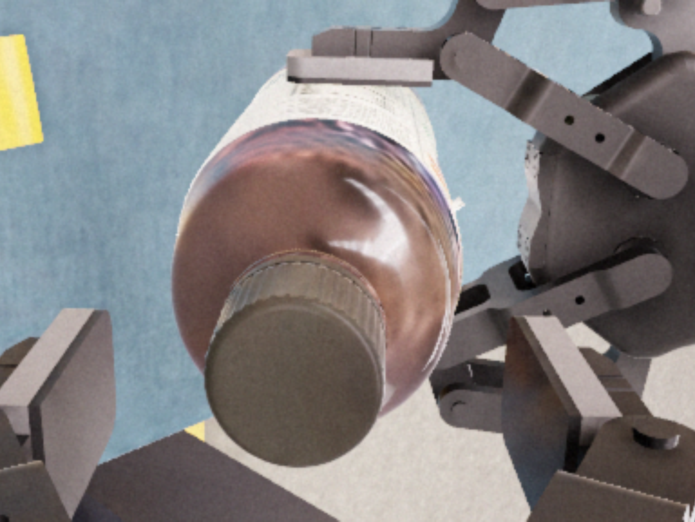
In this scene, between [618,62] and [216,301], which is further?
[618,62]

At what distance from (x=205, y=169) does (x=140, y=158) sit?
0.810ft

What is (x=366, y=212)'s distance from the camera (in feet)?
0.554

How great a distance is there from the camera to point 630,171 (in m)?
0.234

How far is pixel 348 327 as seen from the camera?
0.141 meters

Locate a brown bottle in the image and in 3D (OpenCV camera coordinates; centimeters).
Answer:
(386, 171), at (0.7, -1.7, 17.6)

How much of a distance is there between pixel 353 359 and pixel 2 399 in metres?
0.053

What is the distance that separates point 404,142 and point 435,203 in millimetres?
20

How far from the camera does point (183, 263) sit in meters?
0.176

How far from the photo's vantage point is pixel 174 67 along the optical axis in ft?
1.416

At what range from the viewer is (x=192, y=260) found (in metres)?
0.174

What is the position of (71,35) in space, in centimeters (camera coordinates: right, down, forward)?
(-11.7, -9.6, 38.8)

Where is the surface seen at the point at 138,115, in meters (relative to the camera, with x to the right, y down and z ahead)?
(-0.096, -0.067, 0.423)

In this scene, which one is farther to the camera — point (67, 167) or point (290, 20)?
point (290, 20)

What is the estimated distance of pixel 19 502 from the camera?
82 mm

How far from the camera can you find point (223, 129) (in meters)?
0.463

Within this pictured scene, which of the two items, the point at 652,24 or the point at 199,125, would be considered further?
the point at 199,125

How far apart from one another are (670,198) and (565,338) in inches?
4.78
